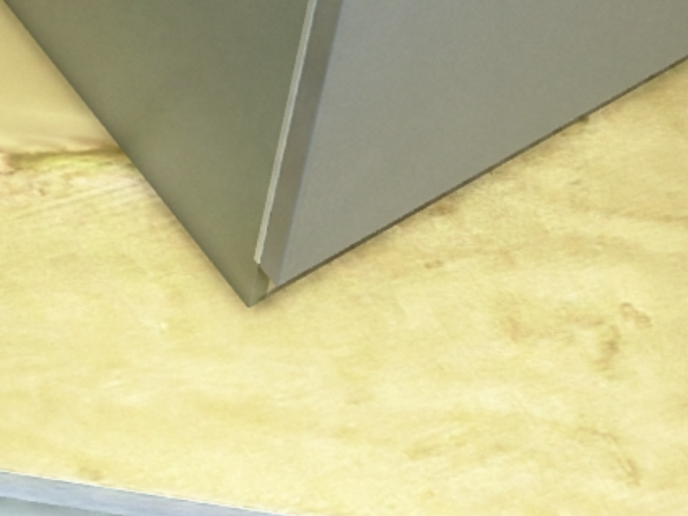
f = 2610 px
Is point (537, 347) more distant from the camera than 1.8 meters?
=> No
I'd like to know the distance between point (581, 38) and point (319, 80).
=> 0.20 meters
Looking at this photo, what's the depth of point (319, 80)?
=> 1.17 meters
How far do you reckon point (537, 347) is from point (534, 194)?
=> 0.10 meters
